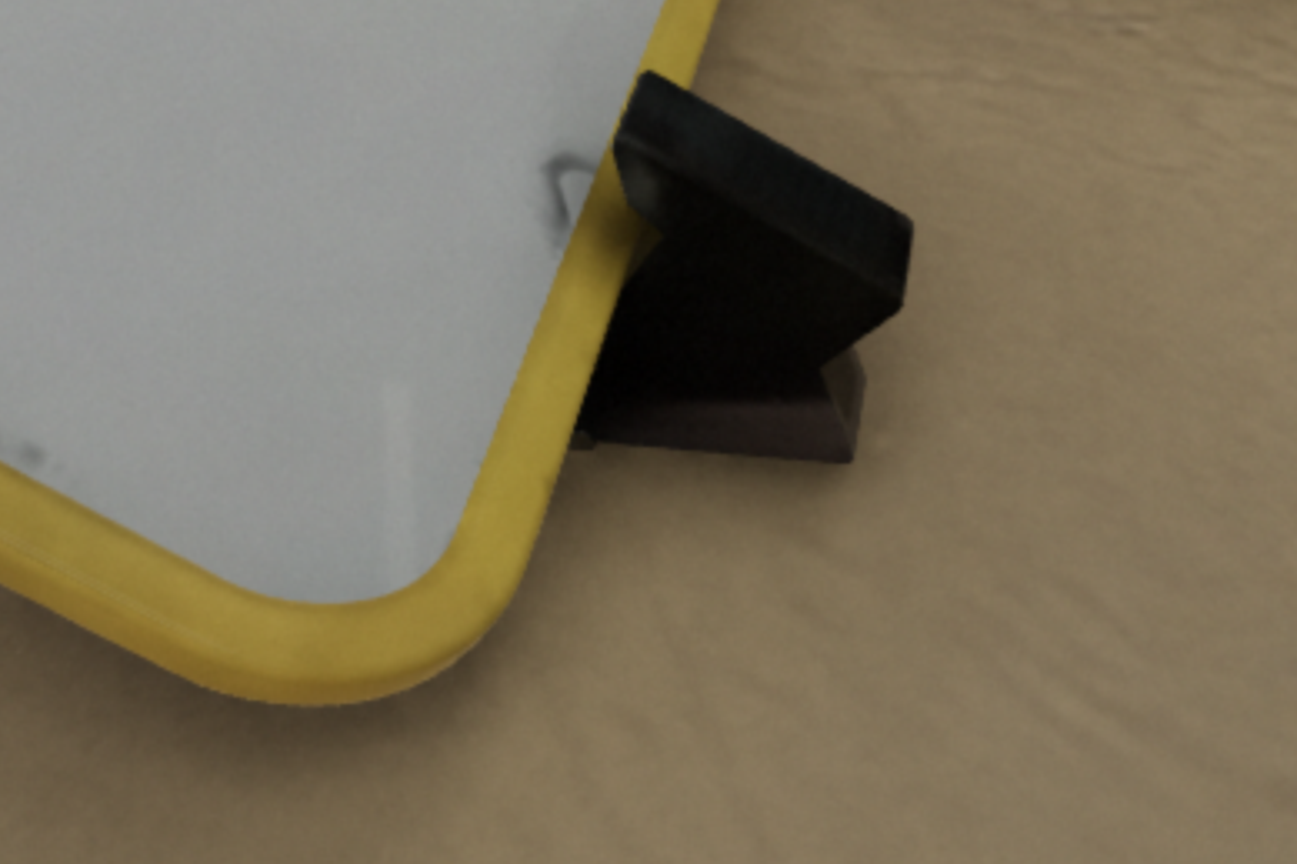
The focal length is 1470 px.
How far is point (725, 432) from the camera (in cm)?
15.3
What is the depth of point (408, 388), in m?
0.125
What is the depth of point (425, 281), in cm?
13.4
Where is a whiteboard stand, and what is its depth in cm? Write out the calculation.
Pixel: (738, 361)
Edge pixels: (724, 453), (770, 139)
Size in the image = √((770 - 724)² + (453 - 139)²) = 317 px
Real size ≈ 3.4 cm
Distance = focal length · real size / size in the image = 1470 · 3.4 / 317 = 15.8 cm
